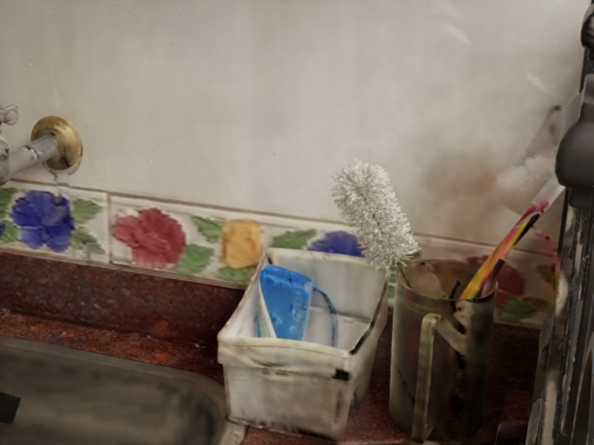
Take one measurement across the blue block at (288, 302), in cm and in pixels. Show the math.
Actual size ≈ 5.1 cm
Edge pixels: (258, 300), (310, 304)
Size in pixels = √((310 − 258)² + (304 − 300)²) = 52 px
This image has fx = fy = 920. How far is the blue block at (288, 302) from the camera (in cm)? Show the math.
Depth = focal length × actual size ÷ size in pixels = 920 × 5.1 ÷ 52 = 90.2 cm
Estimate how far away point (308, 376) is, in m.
0.812
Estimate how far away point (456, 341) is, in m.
0.802
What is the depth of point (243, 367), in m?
0.833
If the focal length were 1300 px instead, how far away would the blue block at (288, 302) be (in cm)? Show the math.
Depth = focal length × actual size ÷ size in pixels = 1300 × 5.1 ÷ 52 = 127.5 cm
